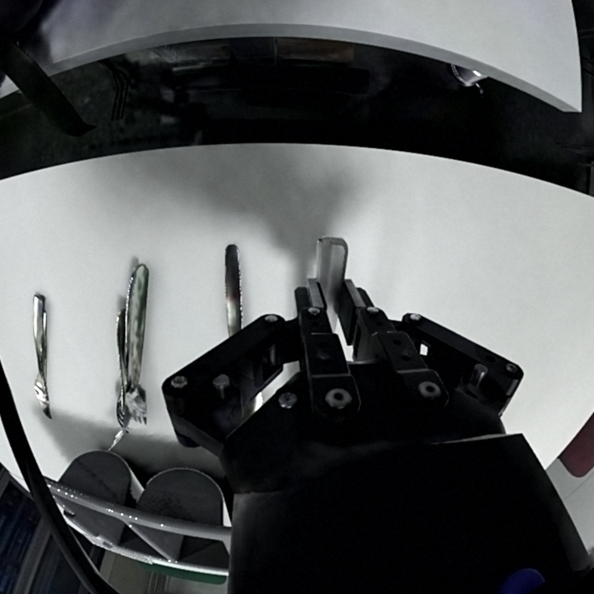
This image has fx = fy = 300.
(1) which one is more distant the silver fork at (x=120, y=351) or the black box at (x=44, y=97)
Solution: silver fork
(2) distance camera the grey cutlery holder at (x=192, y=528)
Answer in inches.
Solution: 9.0
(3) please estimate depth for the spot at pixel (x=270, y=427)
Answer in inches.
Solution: 2.9
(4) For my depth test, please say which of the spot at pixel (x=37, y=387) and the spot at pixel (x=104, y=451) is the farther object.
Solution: spot at pixel (x=104, y=451)
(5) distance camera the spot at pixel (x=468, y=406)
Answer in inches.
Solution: 3.0
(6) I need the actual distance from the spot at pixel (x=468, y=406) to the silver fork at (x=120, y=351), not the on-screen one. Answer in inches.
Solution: 9.4
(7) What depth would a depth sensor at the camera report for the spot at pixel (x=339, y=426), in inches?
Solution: 2.7
